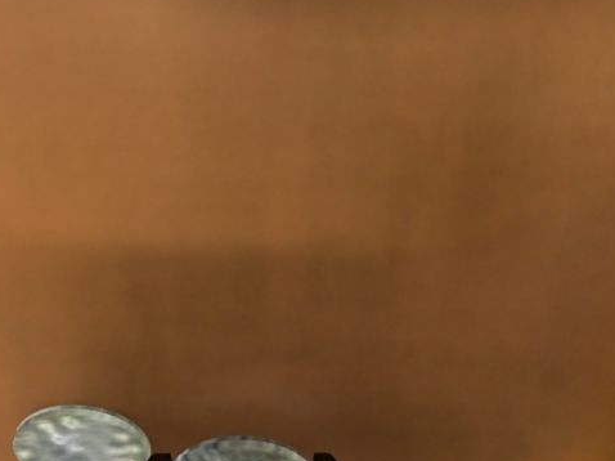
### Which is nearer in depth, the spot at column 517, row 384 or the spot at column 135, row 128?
The spot at column 135, row 128, it seems.

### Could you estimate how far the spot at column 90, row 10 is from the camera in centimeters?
It's roughly 7.5 centimetres from the lens.

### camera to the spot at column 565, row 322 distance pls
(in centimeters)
About 11.1 centimetres.

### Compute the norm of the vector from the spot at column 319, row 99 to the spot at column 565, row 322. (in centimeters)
It comes to 5.7 centimetres.

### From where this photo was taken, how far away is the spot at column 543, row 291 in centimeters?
About 10.6 centimetres from the camera.

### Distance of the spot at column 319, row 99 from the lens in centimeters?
I'd say 8.4 centimetres.

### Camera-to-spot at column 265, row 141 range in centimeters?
8.7 centimetres.

